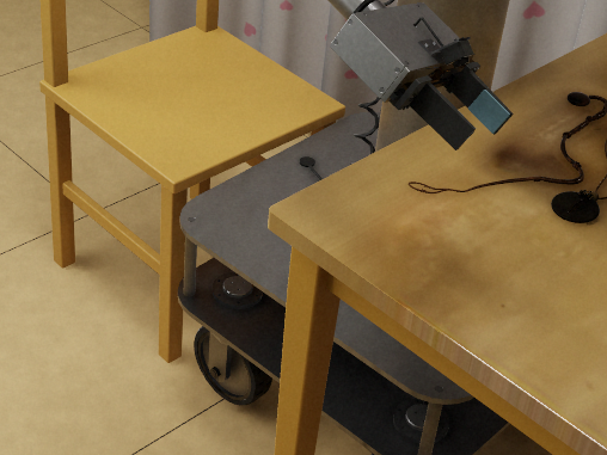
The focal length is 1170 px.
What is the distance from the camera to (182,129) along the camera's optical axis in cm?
208.7

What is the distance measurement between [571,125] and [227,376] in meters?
0.804

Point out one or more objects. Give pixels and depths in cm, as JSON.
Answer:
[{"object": "dark brown cord necklace", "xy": [583, 102], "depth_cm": 166.7}]

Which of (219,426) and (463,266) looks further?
(219,426)

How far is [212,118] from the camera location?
6.962 feet

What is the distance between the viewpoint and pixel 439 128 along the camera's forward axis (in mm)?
1148

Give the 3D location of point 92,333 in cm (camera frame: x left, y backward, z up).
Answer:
(40.9, -229.2, -20.6)

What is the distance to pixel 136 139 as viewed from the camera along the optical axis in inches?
80.77

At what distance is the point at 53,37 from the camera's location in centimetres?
209.5

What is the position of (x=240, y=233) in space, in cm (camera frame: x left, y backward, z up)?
(10.1, -189.8, -1.0)

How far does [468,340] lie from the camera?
126.8 centimetres

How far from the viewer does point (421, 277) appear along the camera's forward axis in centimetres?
134.4

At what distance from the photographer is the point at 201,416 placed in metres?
2.150

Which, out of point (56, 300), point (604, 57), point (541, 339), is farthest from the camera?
point (56, 300)

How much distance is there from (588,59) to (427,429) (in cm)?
61.2

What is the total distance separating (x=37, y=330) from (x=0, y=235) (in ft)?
1.000

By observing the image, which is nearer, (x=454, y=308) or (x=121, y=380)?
(x=454, y=308)

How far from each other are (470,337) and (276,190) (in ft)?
2.563
